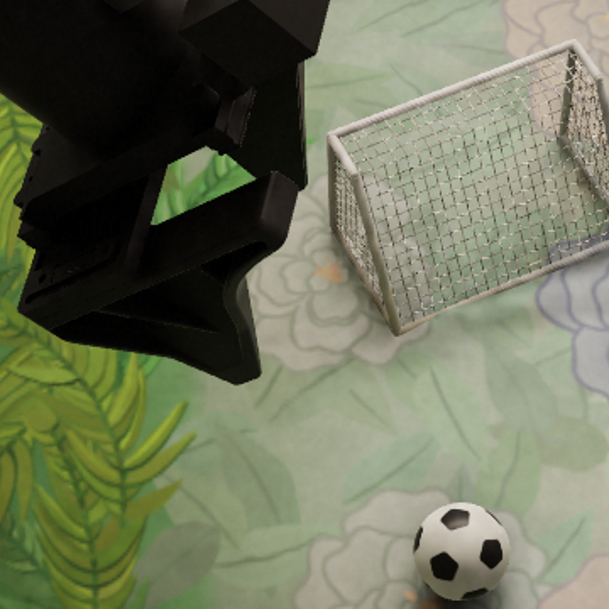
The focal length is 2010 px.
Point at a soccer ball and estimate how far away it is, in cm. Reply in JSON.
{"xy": [452, 540], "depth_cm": 71.4}
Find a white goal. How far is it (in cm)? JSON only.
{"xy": [389, 317], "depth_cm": 79.3}
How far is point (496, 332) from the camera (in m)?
0.80
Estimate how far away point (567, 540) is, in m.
0.76
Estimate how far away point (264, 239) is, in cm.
54.4
